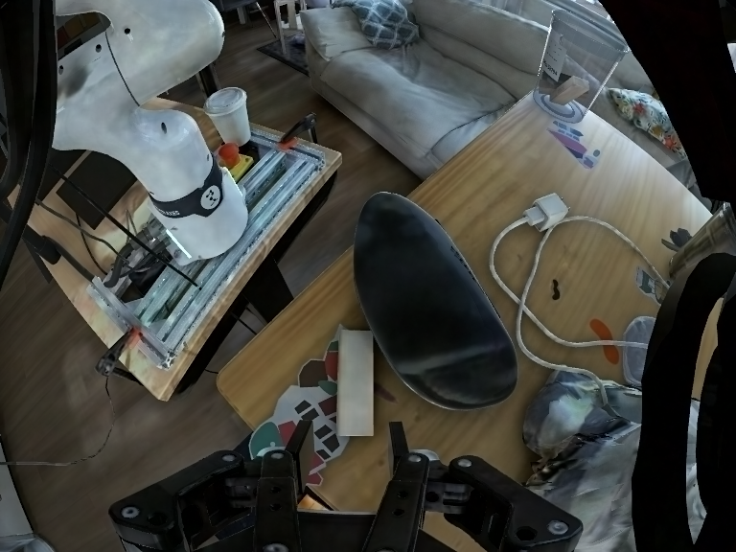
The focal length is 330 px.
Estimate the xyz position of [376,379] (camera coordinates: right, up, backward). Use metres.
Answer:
(0.006, -0.076, -0.238)

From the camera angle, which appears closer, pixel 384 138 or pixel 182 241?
pixel 182 241

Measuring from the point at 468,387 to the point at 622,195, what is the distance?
1.113ft

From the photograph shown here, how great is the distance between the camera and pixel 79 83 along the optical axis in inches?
8.09

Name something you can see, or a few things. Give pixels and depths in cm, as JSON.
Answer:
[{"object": "white charging cable", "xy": [529, 216], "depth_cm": 27.9}, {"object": "white power adapter", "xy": [552, 211], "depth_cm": 27.7}, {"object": "cream wooden block", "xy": [356, 408], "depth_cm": 21.4}, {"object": "white lidded container", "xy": [232, 106], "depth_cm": 55.2}, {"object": "clear plastic container", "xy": [584, 66], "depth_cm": 29.2}]

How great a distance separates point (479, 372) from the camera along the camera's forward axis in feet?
0.601

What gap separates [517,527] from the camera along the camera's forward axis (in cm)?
6.6

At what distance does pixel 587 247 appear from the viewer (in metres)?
0.290

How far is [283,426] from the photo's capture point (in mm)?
219

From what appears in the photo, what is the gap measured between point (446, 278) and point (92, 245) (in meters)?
0.792

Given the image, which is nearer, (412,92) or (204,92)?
(204,92)

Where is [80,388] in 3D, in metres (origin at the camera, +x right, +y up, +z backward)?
(-1.308, -0.513, -1.066)

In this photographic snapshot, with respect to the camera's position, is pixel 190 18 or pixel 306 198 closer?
pixel 190 18

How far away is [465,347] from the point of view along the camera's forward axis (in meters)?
0.188

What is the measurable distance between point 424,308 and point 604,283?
212mm

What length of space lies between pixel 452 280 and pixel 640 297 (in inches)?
9.35

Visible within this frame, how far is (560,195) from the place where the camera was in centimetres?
31.9

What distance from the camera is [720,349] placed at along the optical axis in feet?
0.028
